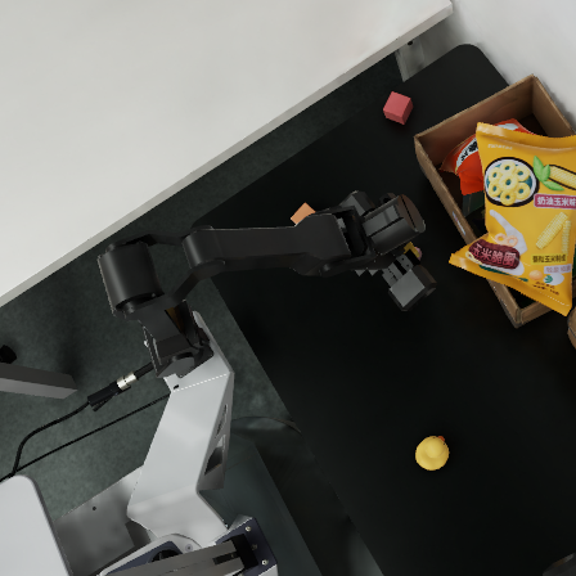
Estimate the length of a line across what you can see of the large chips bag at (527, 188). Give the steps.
Real span ≈ 21.1 cm
Endpoints: (509, 286), (538, 135)
Span in the image = √((538 − 509)² + (286 − 135)²) = 154 px
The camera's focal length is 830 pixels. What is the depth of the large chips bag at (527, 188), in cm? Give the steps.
Depth = focal length × real span ÷ span in the image = 830 × 21.1 ÷ 154 = 113.7 cm
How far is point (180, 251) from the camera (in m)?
2.162
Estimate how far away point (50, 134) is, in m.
1.444
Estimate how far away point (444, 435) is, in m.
1.252
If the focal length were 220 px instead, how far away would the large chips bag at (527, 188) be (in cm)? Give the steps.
Depth = focal length × real span ÷ span in the image = 220 × 21.1 ÷ 154 = 30.1 cm
